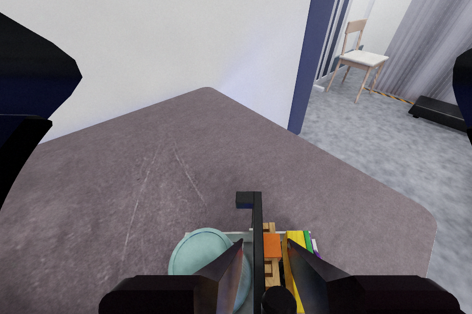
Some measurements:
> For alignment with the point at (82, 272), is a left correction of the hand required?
yep
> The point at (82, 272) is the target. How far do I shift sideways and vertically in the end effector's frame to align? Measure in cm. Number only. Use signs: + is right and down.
-26.5, 10.5
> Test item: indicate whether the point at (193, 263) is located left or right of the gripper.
left
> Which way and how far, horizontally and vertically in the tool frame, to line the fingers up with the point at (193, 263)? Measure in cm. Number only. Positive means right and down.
-6.1, 2.2
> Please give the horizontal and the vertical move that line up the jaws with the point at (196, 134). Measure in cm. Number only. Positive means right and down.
-17.5, -12.1
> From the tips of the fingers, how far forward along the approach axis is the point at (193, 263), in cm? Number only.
1.3
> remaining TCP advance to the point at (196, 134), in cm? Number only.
34.2
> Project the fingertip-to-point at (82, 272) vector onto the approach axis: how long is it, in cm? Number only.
10.9
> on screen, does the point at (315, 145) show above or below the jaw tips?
above
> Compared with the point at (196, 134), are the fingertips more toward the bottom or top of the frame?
bottom
